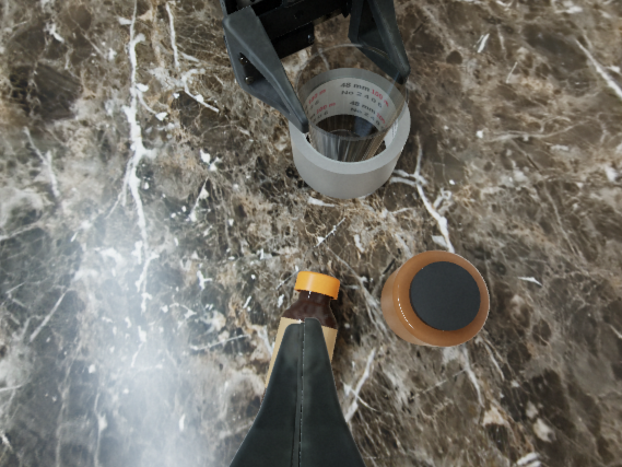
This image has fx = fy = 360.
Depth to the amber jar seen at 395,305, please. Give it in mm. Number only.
238
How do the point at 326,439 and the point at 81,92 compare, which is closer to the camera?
point at 326,439
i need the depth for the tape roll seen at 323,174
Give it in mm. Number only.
279
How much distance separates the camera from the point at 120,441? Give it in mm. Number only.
268
